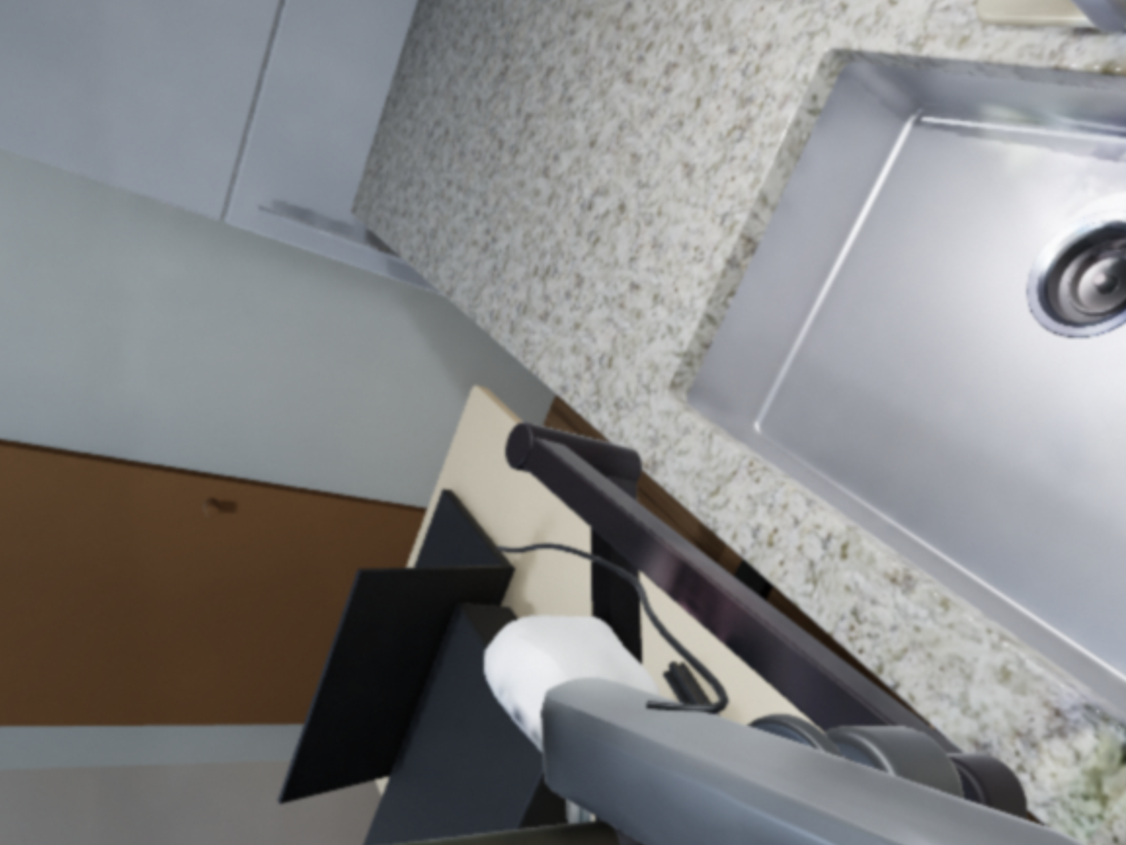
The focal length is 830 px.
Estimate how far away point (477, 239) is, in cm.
136.8
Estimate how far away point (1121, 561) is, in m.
0.681
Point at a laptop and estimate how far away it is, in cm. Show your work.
Location: (373, 689)
Endpoints: (289, 801), (474, 519)
Apparent span = sqrt((474 - 289)**2 + (801 - 519)**2) = 337 px
Real span ~ 46.6 cm
Distance from the camera = focal length * real span / apparent span = 830 * 46.6 / 337 = 114.8 cm
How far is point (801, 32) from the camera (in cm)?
83.7
